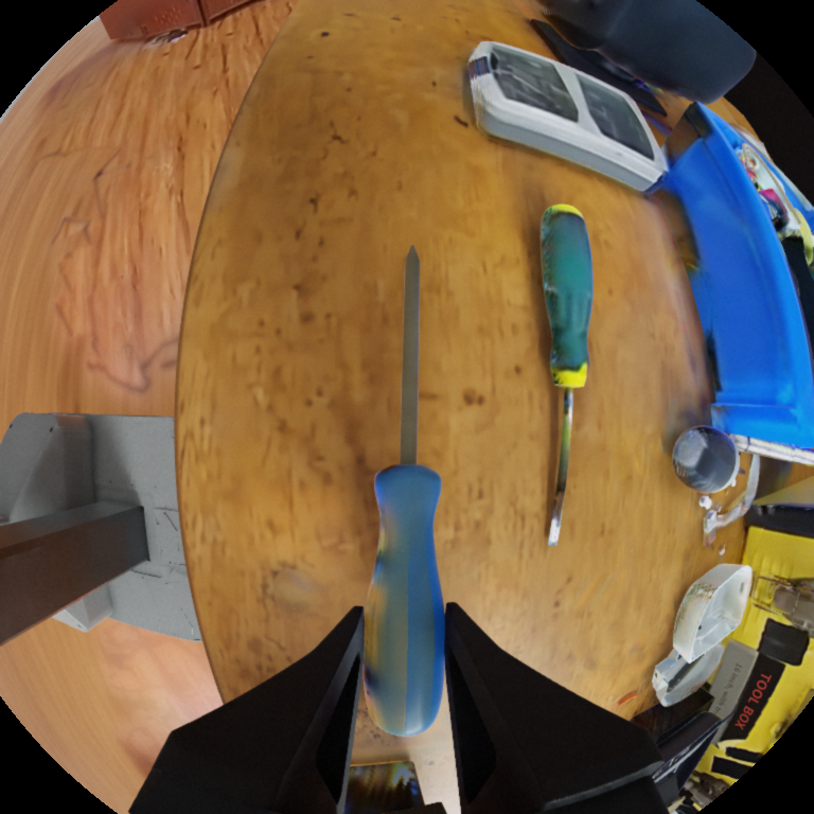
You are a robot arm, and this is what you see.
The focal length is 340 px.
the stubby screwdriver at (713, 472) separation from fingertips: 16.5cm
the curved whitish strip at (742, 508) depth value: 16.6cm
hand lateral shift for the white plastic case at (727, 598): right by 25.7cm
remaining TCP advance to the white plastic case at (727, 598): 4.5cm
